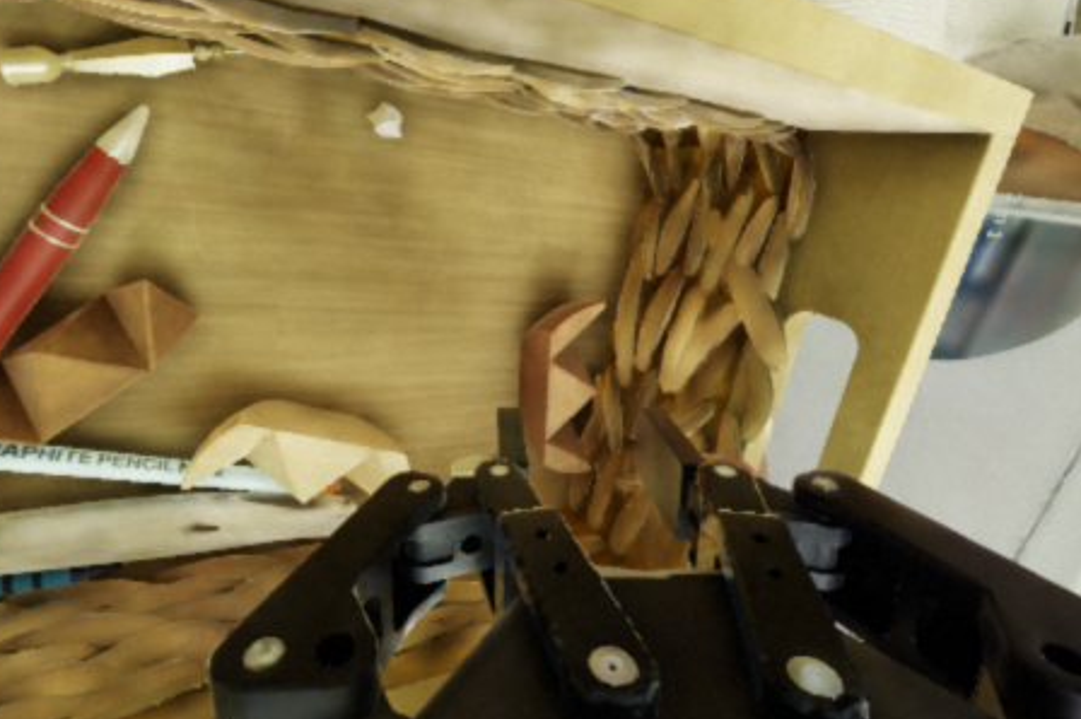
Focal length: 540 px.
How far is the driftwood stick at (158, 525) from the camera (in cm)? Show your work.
Physical span ~ 2.0 cm
Endpoints: (155, 497), (162, 557)
Span in pixels = sqrt((162 - 155)**2 + (557 - 497)**2) = 60 px
Depth = focal length * physical span / span in pixels = 540 * 2.0 / 60 = 18.0 cm
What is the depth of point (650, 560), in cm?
21.5
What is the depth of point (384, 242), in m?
0.184
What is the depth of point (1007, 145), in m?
0.122
